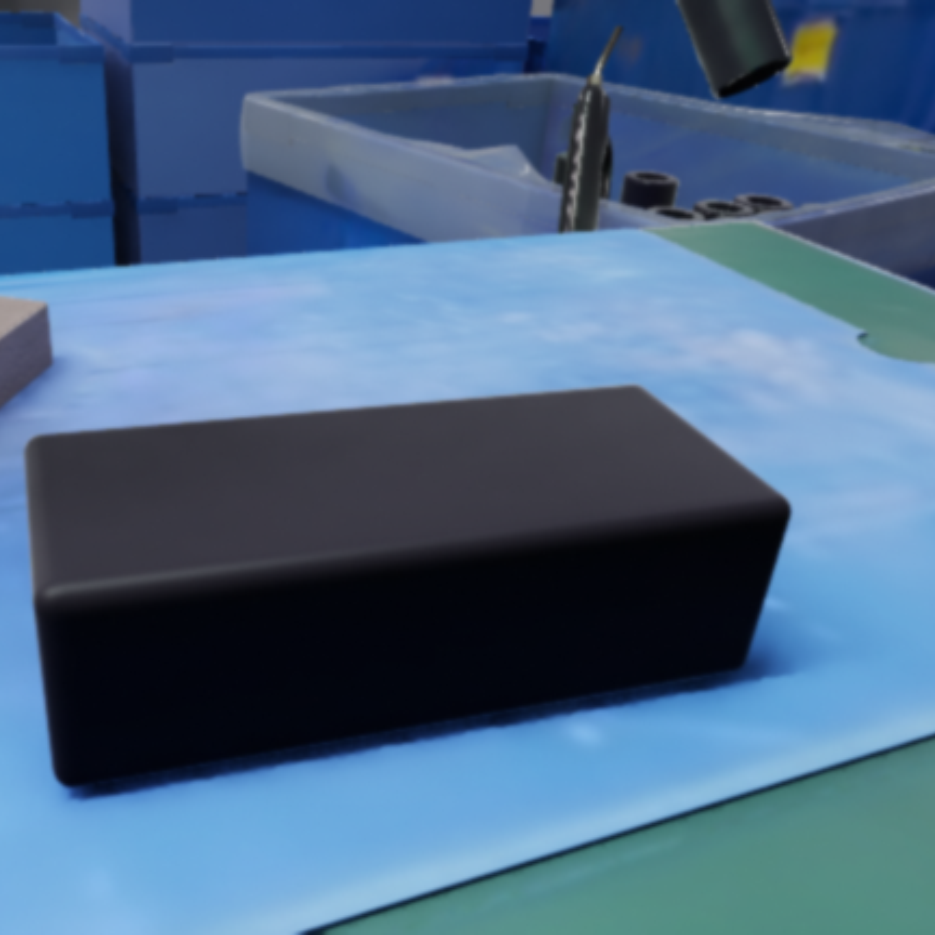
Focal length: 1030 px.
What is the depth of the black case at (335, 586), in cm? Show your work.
Physical size ~ 15.1 cm
Edges: (34, 612), (781, 549)
Size in the image = sqrt((781 - 34)**2 + (612 - 549)**2) = 750 px
Distance from the camera = focal length * physical size / size in the image = 1030 * 15.1 / 750 = 20.7 cm
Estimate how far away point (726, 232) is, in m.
0.585
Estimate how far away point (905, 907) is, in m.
0.187
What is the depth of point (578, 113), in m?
0.652
